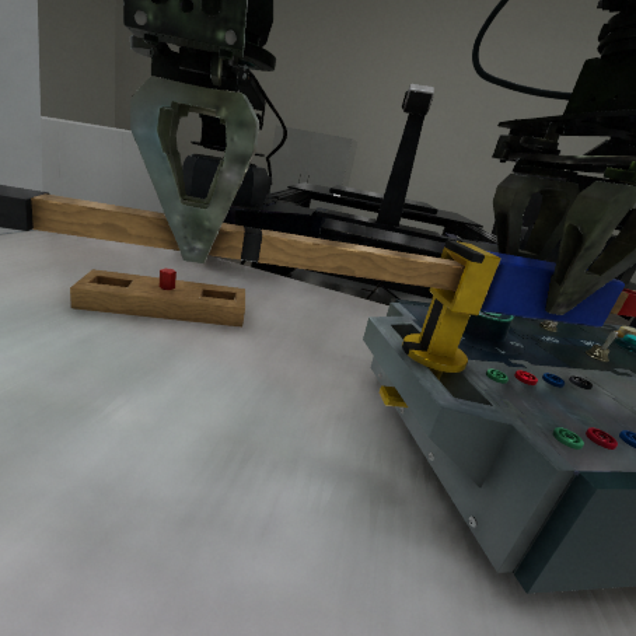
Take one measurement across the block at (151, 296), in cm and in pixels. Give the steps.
True span ≈ 19.0 cm
Opposite edges: (70, 287), (245, 307)
Span in the image = sqrt((245 - 70)^2 + (307 - 287)^2) = 176 px
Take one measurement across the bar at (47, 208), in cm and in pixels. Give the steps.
True span ≈ 2.0 cm
Opposite edges: (44, 230), (50, 193)
Span in the image = sqrt((50 - 44)^2 + (230 - 193)^2) = 37 px
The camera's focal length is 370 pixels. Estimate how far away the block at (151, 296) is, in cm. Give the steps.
Distance = focal length * true span / span in the image = 370 * 19.0 / 176 = 39.9 cm
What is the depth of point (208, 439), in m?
0.27
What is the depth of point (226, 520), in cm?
21.5
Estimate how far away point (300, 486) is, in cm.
24.7
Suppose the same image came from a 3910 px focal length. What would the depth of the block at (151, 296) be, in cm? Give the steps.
Distance = focal length * true span / span in the image = 3910 * 19.0 / 176 = 422.1 cm
